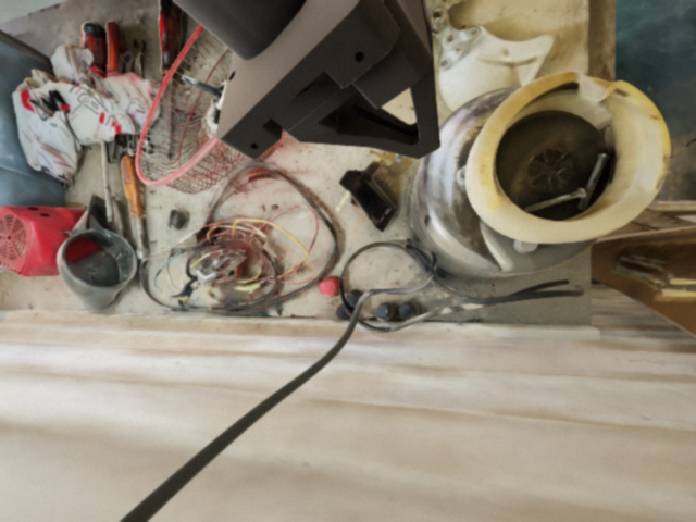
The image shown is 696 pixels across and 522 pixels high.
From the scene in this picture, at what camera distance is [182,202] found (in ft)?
1.56

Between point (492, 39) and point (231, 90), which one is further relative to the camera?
point (492, 39)

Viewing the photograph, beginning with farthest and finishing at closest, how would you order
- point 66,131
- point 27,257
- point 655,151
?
point 66,131, point 27,257, point 655,151

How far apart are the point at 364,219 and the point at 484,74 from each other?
0.21m

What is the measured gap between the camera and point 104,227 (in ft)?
1.60

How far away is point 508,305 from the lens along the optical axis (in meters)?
0.36

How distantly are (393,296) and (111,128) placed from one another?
1.544ft

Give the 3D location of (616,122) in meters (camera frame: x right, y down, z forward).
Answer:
(0.160, -0.083, 0.186)

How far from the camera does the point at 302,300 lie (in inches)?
16.99

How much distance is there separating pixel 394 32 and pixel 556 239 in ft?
0.55

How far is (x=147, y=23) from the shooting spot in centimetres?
48.1

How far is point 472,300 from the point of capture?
0.835ft

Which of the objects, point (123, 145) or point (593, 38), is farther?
point (123, 145)

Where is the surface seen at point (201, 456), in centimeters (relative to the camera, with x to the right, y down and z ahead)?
(-5.5, 7.3, 11.7)

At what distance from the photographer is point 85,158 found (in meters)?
0.52

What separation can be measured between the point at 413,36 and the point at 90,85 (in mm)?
580

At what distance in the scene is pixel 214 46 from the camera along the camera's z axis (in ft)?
1.48

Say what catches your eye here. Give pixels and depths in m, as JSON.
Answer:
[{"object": "black angular box", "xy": [381, 211], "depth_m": 0.376}, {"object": "red wire fan guard", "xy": [215, 109], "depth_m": 0.408}, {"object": "orange handled nut driver", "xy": [132, 190], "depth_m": 0.477}, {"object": "dark grey power cord", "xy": [157, 496], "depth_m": 0.099}]
